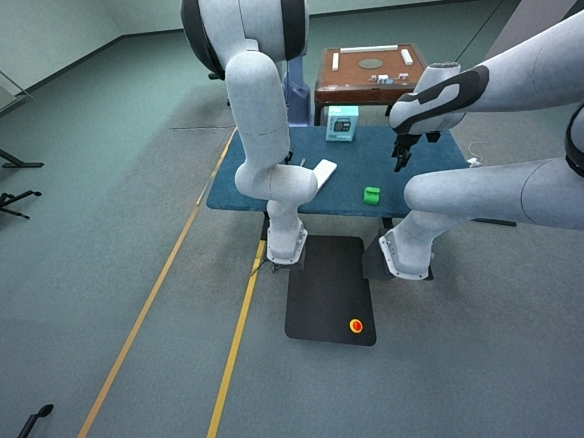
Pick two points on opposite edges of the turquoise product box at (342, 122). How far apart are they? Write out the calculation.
Real size ≈ 16.6 cm
Opposite edges: (328, 121), (355, 124)
Size in pixels = √((355 − 328)² + (124 − 121)²) = 27 px
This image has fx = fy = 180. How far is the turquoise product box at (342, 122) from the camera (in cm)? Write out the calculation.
Depth = focal length × real size ÷ size in pixels = 180 × 16.6 ÷ 27 = 110.7 cm
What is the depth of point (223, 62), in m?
0.307
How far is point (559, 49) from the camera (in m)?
0.223
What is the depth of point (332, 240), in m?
1.405
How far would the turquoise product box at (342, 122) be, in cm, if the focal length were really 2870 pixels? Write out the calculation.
Depth = focal length × real size ÷ size in pixels = 2870 × 16.6 ÷ 27 = 1764.5 cm
